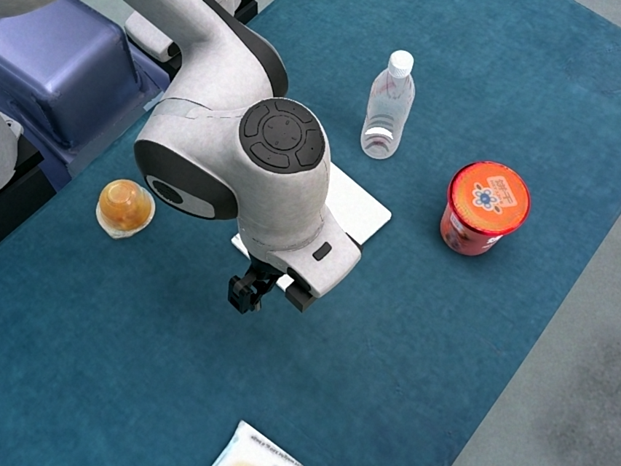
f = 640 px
Question: camera to the orange jelly cup @ (124, 212) distance pls
Tell me briefly.
Answer: Maybe 95.2 centimetres.

Question: How far away from the viewer does point (398, 7) sit? Tell me briefly.
Answer: Maybe 120.0 centimetres.

Question: How far does the camera sit from the clear water bottle @ (391, 103)? Tell me briefly.
Answer: Looks like 91.8 centimetres.

Question: depth of point (456, 401)
Tell me briefly.
Answer: Approximately 90.2 centimetres.

Question: the depth at point (528, 1)? Tell me briefly.
Answer: Maybe 122.1 centimetres.

Question: How much distance lies between the clear water bottle @ (391, 103) and the orange jelly cup @ (124, 212), point to point? Answer in a sentence.
Answer: That's roughly 42.6 centimetres.

Question: Tell me the distance from the viewpoint to point (378, 66). Answer in a sentence.
Answer: The camera is 114.0 centimetres from point (378, 66).

